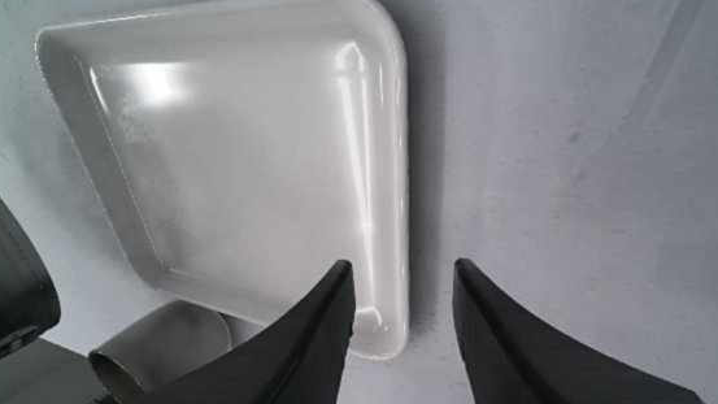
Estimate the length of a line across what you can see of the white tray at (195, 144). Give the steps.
Physical size ≈ 19.6 cm
Edge pixels: (213, 0), (257, 323)
Size in pixels = sqrt((257 - 213)^2 + (323 - 0)^2) = 326 px
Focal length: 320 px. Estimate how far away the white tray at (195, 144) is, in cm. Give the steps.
Distance = focal length * physical size / size in pixels = 320 * 19.6 / 326 = 19.2 cm
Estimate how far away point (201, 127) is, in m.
0.194
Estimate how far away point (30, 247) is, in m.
0.203
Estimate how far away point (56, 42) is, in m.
0.195
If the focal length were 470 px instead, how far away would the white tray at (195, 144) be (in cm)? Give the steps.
Distance = focal length * physical size / size in pixels = 470 * 19.6 / 326 = 28.3 cm
